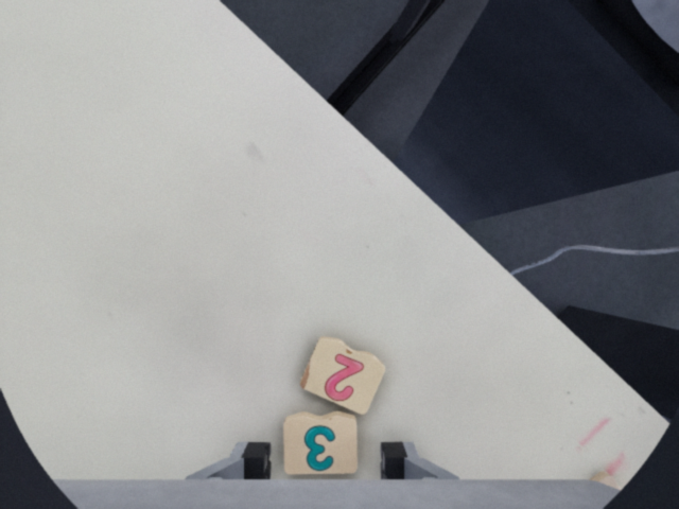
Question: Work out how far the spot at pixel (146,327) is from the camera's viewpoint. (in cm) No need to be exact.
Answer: 21

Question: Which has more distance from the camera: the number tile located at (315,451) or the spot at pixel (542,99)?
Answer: spot at pixel (542,99)

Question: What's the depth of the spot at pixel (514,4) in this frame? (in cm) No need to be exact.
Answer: 23

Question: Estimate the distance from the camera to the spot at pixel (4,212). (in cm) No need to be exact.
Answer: 20

